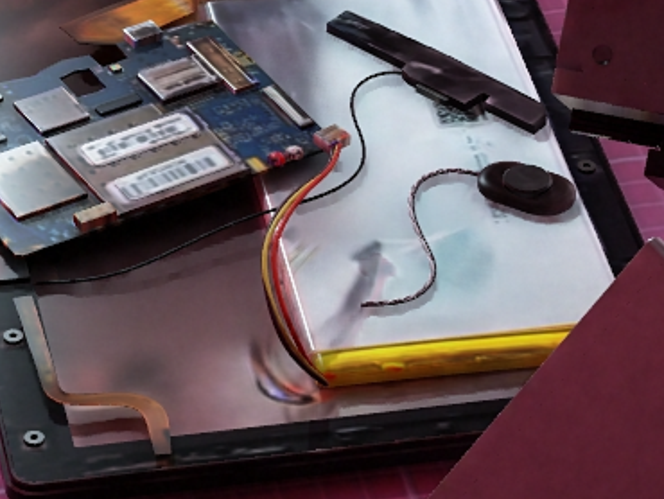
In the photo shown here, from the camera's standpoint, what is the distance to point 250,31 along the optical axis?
1.06 metres

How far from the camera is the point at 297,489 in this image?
92.9 centimetres

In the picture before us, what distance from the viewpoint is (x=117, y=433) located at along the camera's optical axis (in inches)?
36.80

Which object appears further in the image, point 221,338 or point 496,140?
point 496,140

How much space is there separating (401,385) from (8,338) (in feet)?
0.31

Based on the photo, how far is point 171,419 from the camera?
939mm

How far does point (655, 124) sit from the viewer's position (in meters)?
0.90

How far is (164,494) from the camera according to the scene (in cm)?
92.6

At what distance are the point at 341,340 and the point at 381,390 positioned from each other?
0.02 metres

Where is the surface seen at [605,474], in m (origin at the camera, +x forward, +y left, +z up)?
(0.649, -0.045, -0.037)

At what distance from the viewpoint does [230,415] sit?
0.94 m

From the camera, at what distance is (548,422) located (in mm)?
661

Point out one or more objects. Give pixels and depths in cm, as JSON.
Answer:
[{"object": "small black speaker", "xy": [519, 183], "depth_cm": 100.3}, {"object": "black antenna strip", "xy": [428, 61], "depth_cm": 104.8}, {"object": "thin orange ribbon cable", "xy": [36, 343], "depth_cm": 95.2}, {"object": "blue circuit board", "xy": [228, 108], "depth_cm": 102.7}]

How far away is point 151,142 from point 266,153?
1.15 inches

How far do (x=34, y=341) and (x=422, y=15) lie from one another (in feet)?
0.57

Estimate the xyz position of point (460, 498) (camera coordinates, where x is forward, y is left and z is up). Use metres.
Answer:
(0.666, -0.021, -0.042)

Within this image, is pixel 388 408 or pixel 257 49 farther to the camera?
pixel 257 49

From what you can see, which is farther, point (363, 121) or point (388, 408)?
point (363, 121)
